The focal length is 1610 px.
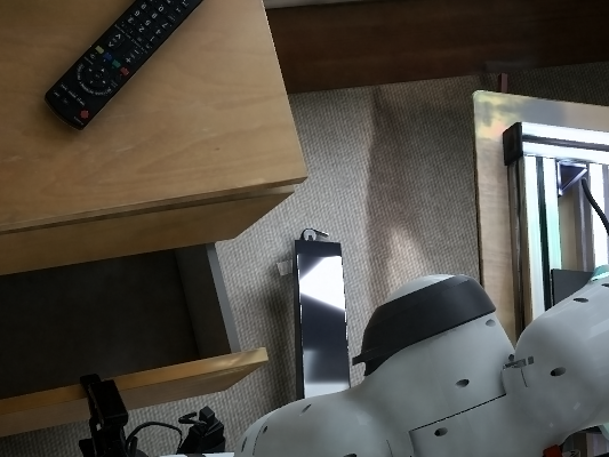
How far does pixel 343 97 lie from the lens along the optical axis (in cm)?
256.0

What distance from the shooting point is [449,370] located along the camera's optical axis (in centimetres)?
125.8

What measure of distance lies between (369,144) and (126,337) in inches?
27.15

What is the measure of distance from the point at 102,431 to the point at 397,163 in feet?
3.095

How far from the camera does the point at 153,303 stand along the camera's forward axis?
6.652 feet

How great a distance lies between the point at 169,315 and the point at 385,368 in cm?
78.4

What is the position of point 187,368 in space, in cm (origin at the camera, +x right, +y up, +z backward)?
(-13.3, -16.0, -184.2)

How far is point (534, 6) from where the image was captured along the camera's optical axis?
108.04 inches

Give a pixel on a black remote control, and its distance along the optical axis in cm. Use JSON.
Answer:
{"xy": [91, 96], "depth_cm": 156.5}

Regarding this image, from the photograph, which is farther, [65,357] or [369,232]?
[369,232]

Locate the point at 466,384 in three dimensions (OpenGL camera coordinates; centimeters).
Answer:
(12.7, -12.2, -126.1)

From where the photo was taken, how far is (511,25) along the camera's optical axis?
106.96 inches

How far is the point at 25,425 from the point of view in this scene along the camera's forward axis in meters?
1.900

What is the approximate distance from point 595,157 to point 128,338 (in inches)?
24.63

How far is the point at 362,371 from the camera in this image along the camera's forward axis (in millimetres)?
2425

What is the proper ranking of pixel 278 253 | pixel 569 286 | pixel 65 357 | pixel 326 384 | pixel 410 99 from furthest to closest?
pixel 410 99, pixel 278 253, pixel 326 384, pixel 65 357, pixel 569 286

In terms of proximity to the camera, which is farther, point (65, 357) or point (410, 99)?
point (410, 99)

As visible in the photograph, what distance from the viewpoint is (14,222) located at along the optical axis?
1.532 meters
